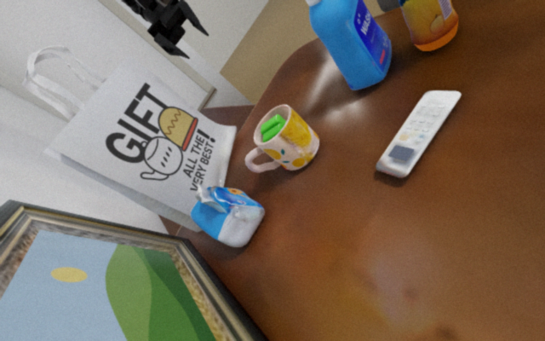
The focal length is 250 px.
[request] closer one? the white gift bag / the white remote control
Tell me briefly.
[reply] Going with the white remote control.
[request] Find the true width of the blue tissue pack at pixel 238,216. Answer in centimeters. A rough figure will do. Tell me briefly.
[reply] I'd say 13 cm.
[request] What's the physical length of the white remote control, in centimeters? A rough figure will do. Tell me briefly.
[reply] 14 cm end to end.
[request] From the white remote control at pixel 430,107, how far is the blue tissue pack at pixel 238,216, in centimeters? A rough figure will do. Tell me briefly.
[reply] It's about 35 cm.
